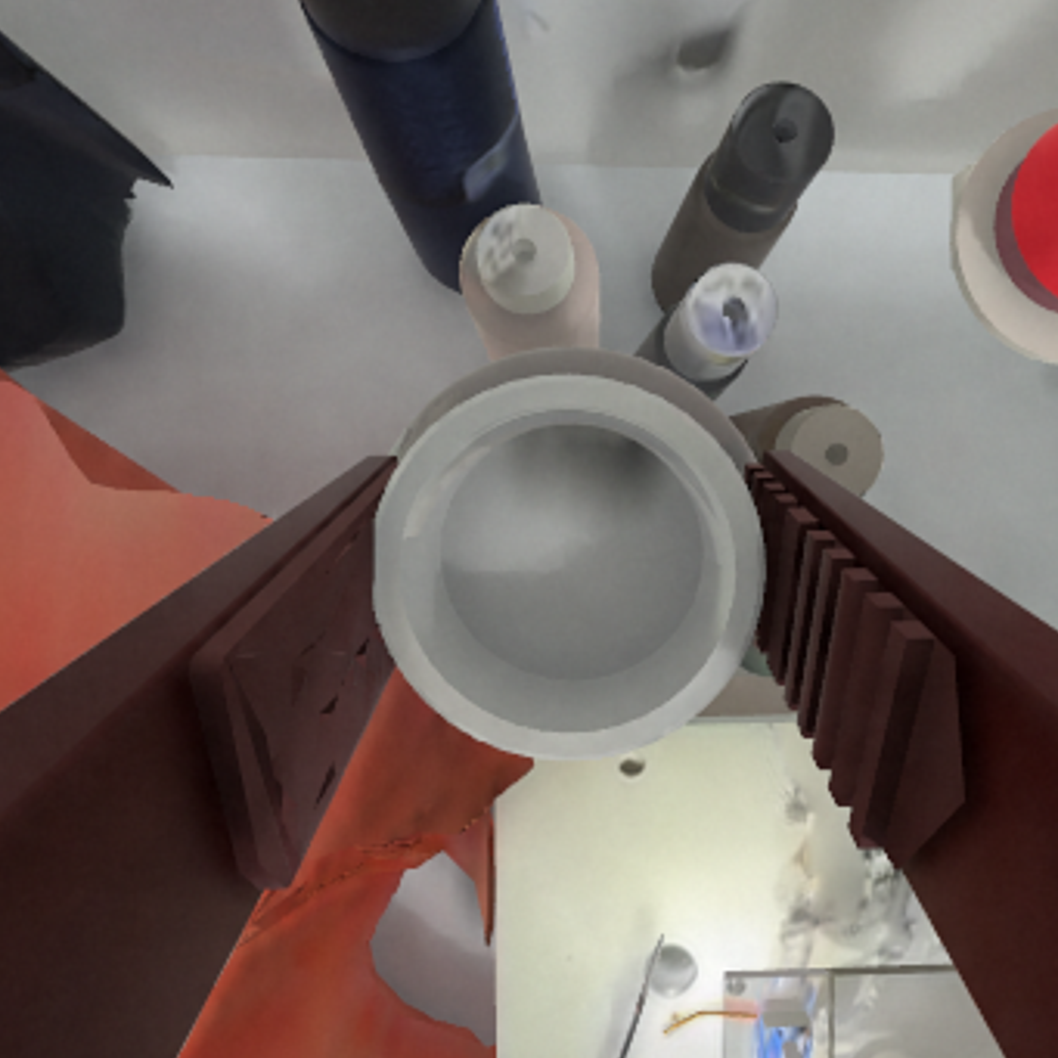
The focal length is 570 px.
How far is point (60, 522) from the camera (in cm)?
13.7
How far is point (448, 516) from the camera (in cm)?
7.7
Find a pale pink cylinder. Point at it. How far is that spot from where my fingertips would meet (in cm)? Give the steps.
Where the fingertips would meet: at (582, 531), depth ≈ 8.0 cm
Pale pink cylinder: at (556, 286), depth ≈ 17.0 cm
Forward = object depth − fingertip depth = 17.0 − 8.0 = 9.0 cm
Right of the fingertips ≈ -1.0 cm
Down from the fingertips ≈ -6.9 cm
Straight-line distance = √(forward² + right² + down²) = √(9.0² + (-1.0)² + (-6.9)²) = 11.4 cm
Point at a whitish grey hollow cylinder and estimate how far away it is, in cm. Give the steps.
Position in the image: (572, 606)
Opposite edges: (569, 348), (569, 759)
Apparent span = 759 − 348 = 411 px
True span ≈ 5.5 cm
Distance from the camera = focal length × true span ÷ apparent span = 570 × 5.5 ÷ 411 = 7.6 cm
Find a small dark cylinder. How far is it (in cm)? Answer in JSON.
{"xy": [743, 169], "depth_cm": 17.4}
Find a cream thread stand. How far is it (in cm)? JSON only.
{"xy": [978, 290], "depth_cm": 16.0}
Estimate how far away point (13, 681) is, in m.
0.129
